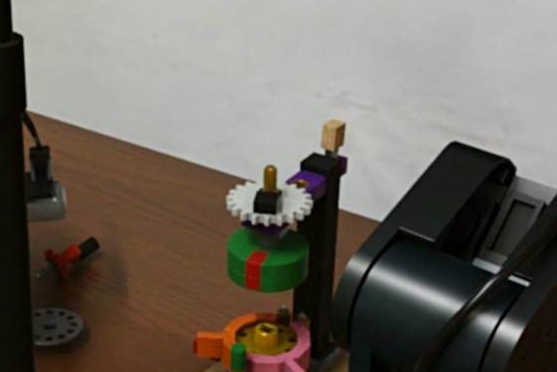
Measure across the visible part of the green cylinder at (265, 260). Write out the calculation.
Real span: about 7.0 cm
Edges: (227, 260), (307, 260)
Apparent span = 307 - 227 = 80 px
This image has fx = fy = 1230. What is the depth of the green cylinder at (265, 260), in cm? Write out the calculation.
Depth = focal length * real span / apparent span = 1230 * 7.0 / 80 = 107.6 cm
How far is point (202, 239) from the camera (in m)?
1.468
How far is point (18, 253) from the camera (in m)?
0.695
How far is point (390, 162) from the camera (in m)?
1.476
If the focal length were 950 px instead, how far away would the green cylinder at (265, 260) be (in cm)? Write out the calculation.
Depth = focal length * real span / apparent span = 950 * 7.0 / 80 = 83.1 cm
